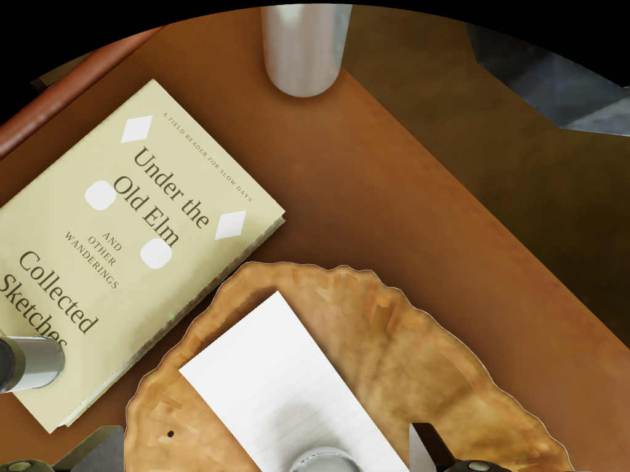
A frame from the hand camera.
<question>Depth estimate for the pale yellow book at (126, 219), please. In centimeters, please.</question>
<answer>39.8</answer>
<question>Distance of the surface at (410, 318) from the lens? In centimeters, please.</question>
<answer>38.4</answer>
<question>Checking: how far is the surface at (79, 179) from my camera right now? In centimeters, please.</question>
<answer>40.2</answer>
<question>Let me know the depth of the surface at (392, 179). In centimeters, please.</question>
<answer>44.7</answer>
